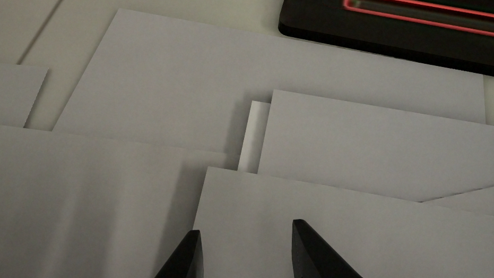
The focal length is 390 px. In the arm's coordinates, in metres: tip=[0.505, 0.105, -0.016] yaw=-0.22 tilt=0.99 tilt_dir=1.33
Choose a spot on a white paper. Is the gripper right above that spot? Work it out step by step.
White paper: at (480, 201)
Where the gripper would land: (243, 269)
Gap right in the image ≈ 0.100 m
Gap up in the image ≈ 0.024 m
Image right, in the arm's axes = (cos(yaw), sin(yaw)) = (cos(-0.22), sin(-0.22)) = (0.976, -0.218)
Image up, in the arm's axes = (-sin(yaw), cos(yaw)) = (0.218, 0.976)
Move = gap right · image right + gap up · image up = 0.100 · (0.976, -0.218) + 0.024 · (0.218, 0.976) = (0.103, 0.002) m
Target = tip + move = (0.505, 0.105) + (0.103, 0.002) = (0.608, 0.107) m
Distance to move = √(0.103² + 0.002²) = 0.103 m
Lined up (within 0.02 m)? 0.103 ≥ 0.02, so no
